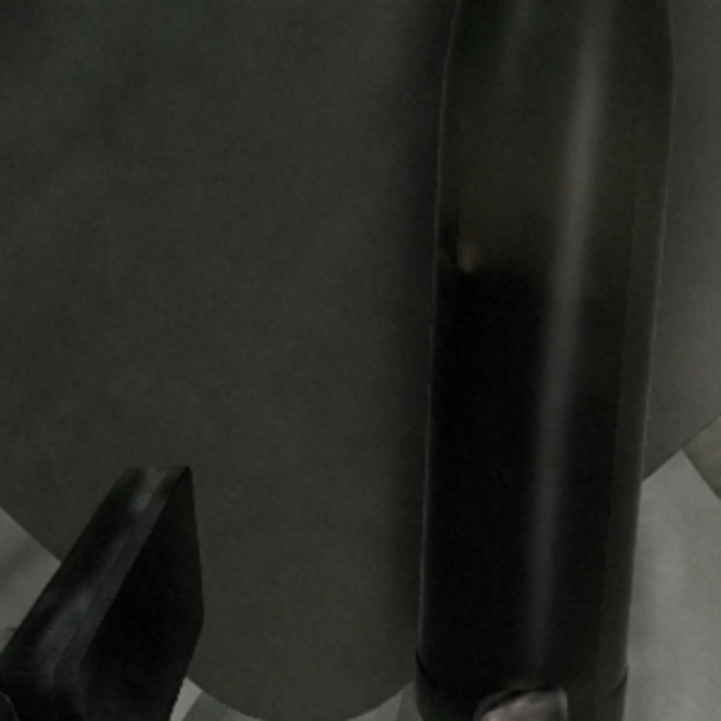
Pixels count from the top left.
> Does the spot at pixel x=318, y=527 sit beyond the 28 cm mark from the camera?
A. Yes B. No
B. No
> Length of the straight line joining the black cylinder @ x=525, y=49 and the spot at pixel x=275, y=481?
A. 11 cm B. 2 cm C. 6 cm D. 3 cm
A. 11 cm
> Need to know if the spot at pixel x=275, y=481 is further from the camera than the black cylinder @ x=525, y=49.
A. No B. Yes
B. Yes
> If you measured straight from the spot at pixel x=133, y=335 to the spot at pixel x=674, y=695 with a ruler, what would you get?
A. 57 cm B. 95 cm
A. 57 cm
> What's the distance to the spot at pixel x=272, y=198 from the camera position?
A. 181 cm B. 42 cm C. 20 cm D. 87 cm
C. 20 cm
> Can you tell how far the spot at pixel x=356, y=407 is from the camera?
A. 55 cm B. 34 cm C. 89 cm D. 21 cm
D. 21 cm
> What's the length of the vector from the spot at pixel x=272, y=198 to the spot at pixel x=356, y=407?
A. 5 cm B. 2 cm
A. 5 cm
> Does the spot at pixel x=597, y=66 lie farther from the camera than the spot at pixel x=133, y=335?
A. Yes B. No
B. No
